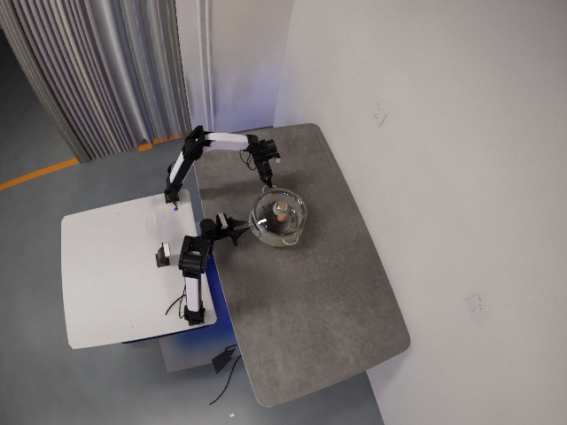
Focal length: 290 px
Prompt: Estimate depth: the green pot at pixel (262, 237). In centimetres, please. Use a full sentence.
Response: The camera sees the green pot at pixel (262, 237) at a depth of 128 cm.

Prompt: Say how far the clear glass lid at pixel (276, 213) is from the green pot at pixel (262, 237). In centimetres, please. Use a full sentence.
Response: The estimated distance from the green pot at pixel (262, 237) to the clear glass lid at pixel (276, 213) is 13 cm.

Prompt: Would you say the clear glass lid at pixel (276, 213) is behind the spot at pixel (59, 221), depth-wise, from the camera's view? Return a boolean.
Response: False

